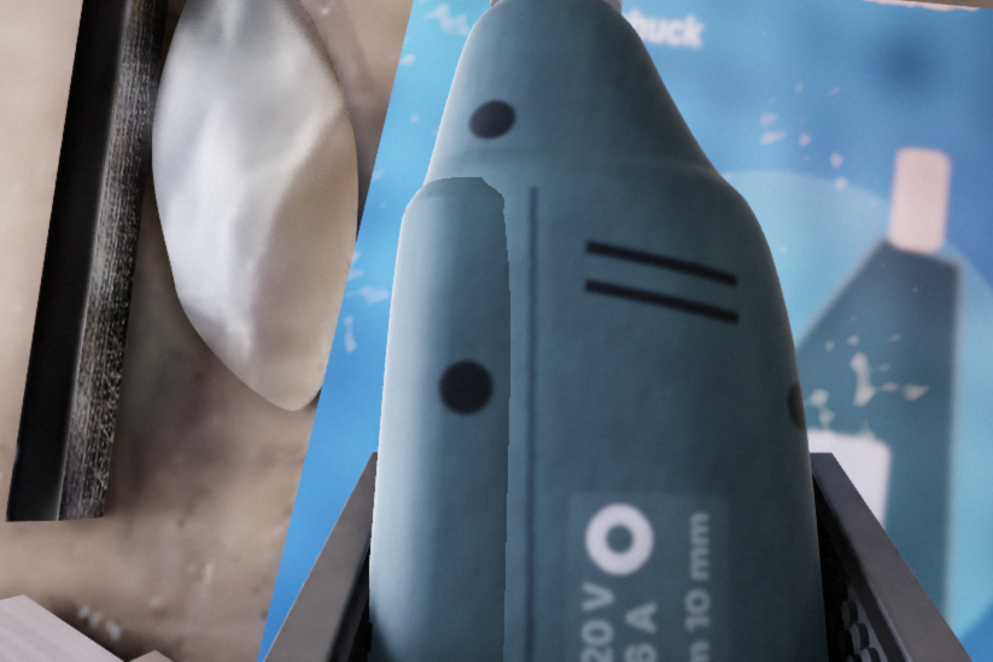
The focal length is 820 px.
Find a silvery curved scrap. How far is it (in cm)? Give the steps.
Pixel: (243, 205)
Endpoints: (154, 185), (358, 185)
Apparent size = 358 - 154 = 204 px
Actual size ≈ 5.7 cm
Depth = focal length · actual size / apparent size = 820 · 5.7 / 204 = 22.9 cm
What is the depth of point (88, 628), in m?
0.223
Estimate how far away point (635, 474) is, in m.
0.098
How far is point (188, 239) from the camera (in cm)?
23.7
